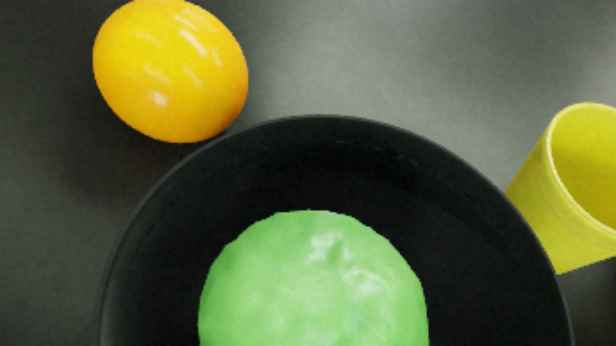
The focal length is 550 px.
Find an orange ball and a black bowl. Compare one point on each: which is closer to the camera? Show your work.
Orange ball: pixel (156, 66), depth ≈ 25.4 cm
Black bowl: pixel (263, 161), depth ≈ 22.7 cm
Comparison: 22.7 < 25.4
Closer to the camera: black bowl
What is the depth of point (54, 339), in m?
0.24
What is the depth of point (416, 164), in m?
0.24
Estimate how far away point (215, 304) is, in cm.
16.9
